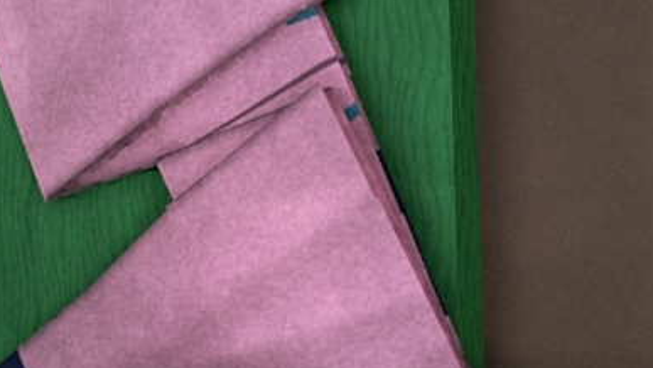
[request] What depth does the camera see the surface at (375, 44) at?
[reply] Around 437 millimetres
[request] Which is the far one, the surface at (53, 269) or the surface at (392, 321)?
[reply] The surface at (53, 269)
[request] What depth would a depth sensor at the camera report for the surface at (242, 367)?
[reply] Around 464 millimetres
[request] What's the range from the camera to the surface at (56, 152)?
[reply] Around 522 millimetres
